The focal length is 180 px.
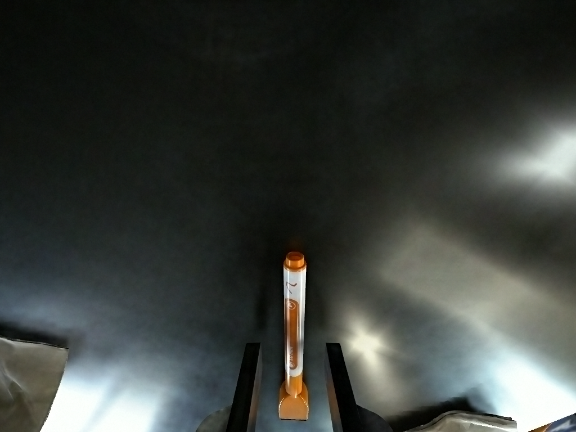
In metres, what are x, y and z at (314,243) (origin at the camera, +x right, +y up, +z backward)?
(0.012, -0.013, -0.087)

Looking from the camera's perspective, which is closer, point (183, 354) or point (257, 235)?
point (257, 235)

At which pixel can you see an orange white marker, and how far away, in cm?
(297, 304), 8.5 cm

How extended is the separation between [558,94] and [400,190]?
0.203 feet

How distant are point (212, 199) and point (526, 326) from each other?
0.187 meters

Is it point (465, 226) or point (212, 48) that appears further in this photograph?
point (465, 226)

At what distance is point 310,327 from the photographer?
0.344 ft

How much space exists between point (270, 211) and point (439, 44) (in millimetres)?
83

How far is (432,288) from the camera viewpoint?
9.6cm

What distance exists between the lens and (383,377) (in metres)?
0.121

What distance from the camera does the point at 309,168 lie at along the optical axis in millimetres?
75

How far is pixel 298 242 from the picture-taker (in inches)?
3.40

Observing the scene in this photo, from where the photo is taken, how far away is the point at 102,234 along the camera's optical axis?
8.4cm

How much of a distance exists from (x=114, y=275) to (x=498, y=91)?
0.181 m

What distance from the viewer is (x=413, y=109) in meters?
0.068

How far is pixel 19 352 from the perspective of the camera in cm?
10.2

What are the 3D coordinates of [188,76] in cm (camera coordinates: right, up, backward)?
(-3.5, 4.9, -6.4)

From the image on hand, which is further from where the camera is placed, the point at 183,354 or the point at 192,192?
the point at 183,354
